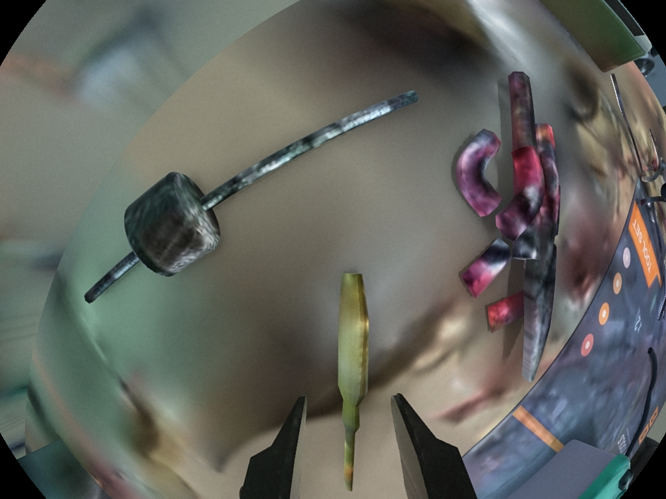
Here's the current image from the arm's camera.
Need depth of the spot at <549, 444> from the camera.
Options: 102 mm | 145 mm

102 mm

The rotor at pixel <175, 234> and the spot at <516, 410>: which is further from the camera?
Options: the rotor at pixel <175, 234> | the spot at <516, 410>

the spot at <516, 410>

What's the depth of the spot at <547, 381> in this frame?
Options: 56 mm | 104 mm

104 mm

